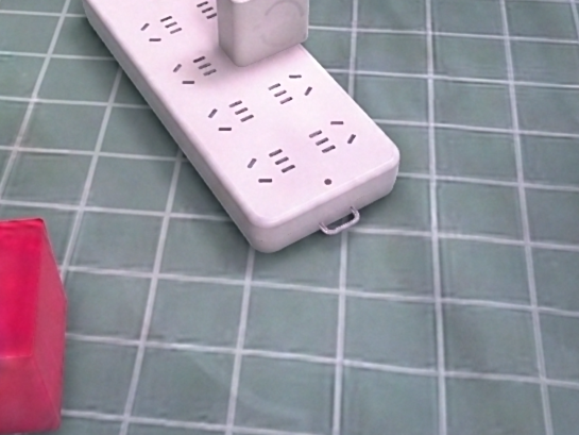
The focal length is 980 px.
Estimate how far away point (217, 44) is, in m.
0.59
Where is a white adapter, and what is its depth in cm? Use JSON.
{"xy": [250, 31], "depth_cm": 55.3}
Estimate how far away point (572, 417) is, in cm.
44.4
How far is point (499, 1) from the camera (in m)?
0.65
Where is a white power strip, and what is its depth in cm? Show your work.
Position in the image: (163, 5)
Endpoints: (173, 137), (300, 44)
Span in the image = sqrt((300 - 173)^2 + (137 - 44)^2) = 157 px
True span ≈ 9.5 cm
Distance = focal length * true span / span in the image = 980 * 9.5 / 157 = 59.3 cm
